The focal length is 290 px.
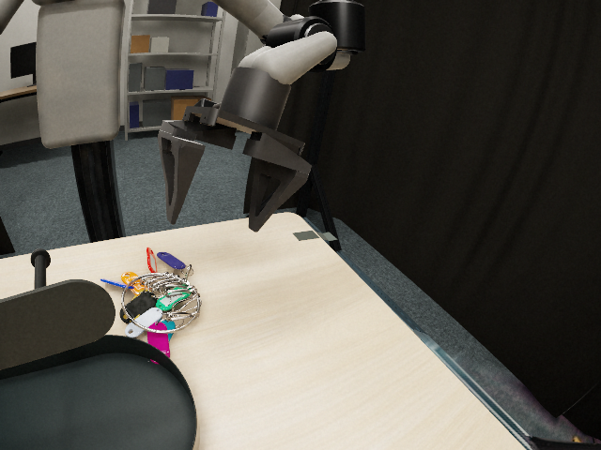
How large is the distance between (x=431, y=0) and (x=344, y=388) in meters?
1.642

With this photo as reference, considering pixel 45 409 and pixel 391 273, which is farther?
pixel 391 273

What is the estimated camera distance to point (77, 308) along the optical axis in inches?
2.54

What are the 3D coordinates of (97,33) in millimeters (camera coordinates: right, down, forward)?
(-351, -331, 333)

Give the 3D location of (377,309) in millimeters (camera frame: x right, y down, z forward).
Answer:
(96, 105, 340)

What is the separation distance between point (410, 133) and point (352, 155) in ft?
1.399

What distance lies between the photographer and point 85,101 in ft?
1.278

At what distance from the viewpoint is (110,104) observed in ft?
1.379

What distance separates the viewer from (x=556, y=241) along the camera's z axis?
84.0 cm

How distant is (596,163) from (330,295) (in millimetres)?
1139

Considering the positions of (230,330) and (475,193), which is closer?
(230,330)

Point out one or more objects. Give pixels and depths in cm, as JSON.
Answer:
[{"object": "metal key ring", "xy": [140, 319], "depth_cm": 25.8}]

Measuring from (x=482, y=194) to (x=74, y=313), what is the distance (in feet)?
4.491

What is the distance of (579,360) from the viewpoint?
0.715m

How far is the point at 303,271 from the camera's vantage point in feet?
1.248

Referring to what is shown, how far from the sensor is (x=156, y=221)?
1570 millimetres

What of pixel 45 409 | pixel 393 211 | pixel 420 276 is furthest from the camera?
pixel 393 211

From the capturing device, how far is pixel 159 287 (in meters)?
0.294
